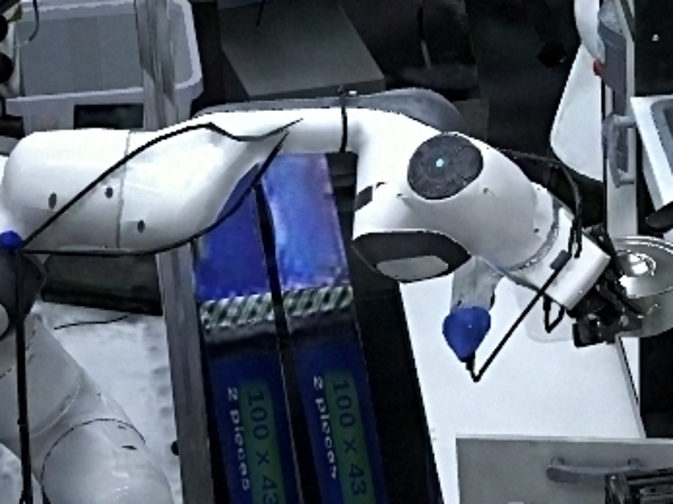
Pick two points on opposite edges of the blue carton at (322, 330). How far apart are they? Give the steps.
Real size ≈ 9.1 cm
Opposite edges: (289, 337), (358, 324)
Size in pixels = √((358 - 289)² + (337 - 324)²) = 70 px
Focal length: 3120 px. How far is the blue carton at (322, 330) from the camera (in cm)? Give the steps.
Distance from the camera = focal length · real size / size in pixels = 3120 · 9.1 / 70 = 405.6 cm
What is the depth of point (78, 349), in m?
4.387
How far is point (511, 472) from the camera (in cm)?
321.7
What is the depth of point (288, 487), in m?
4.057
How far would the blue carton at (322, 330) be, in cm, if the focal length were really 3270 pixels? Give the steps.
Distance from the camera = focal length · real size / size in pixels = 3270 · 9.1 / 70 = 425.1 cm
